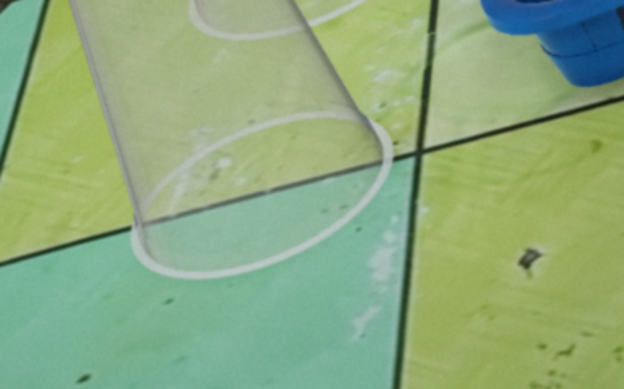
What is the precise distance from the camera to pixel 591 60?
4.319 feet

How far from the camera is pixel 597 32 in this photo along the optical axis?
1.308 m

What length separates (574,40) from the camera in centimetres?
131.0

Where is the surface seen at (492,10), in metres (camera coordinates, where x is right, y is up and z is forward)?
(0.068, 0.069, 1.306)

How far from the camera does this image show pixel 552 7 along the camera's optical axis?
129.0 centimetres

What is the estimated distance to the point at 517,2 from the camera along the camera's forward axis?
1304 millimetres

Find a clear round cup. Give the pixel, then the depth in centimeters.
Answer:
[229, 145], 128.8 centimeters

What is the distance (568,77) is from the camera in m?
1.330

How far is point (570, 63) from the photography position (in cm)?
132.0

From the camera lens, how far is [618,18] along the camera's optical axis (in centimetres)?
130.5
